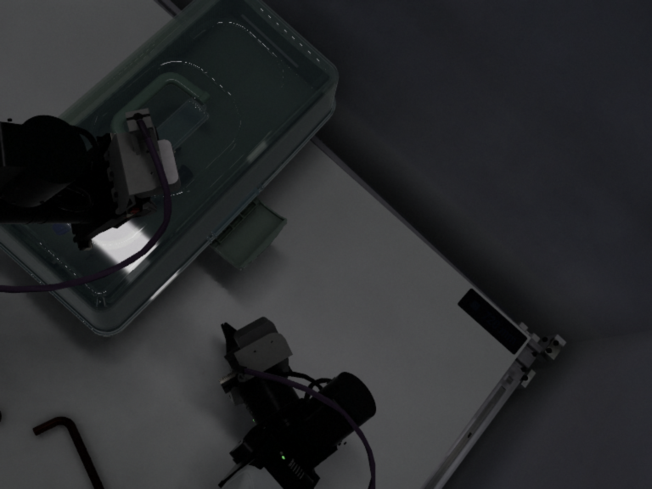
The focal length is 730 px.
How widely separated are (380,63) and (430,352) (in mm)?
409

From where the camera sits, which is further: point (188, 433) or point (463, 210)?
point (463, 210)

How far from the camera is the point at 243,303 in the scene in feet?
3.291

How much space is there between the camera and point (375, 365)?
3.347 feet

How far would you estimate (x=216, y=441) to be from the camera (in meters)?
0.951

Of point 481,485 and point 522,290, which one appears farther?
point 522,290

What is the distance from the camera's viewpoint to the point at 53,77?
1.027 meters

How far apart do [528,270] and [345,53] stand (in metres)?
0.402

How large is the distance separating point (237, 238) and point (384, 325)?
254 mm

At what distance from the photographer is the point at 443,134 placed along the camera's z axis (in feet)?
3.096

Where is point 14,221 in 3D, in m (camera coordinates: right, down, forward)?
(-0.267, -0.020, 0.628)

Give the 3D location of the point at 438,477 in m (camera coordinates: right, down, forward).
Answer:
(0.157, 0.325, 1.019)

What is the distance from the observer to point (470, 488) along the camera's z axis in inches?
40.34

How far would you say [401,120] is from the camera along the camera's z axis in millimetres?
985

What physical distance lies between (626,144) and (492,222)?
30.1 centimetres

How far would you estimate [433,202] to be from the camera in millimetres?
1094
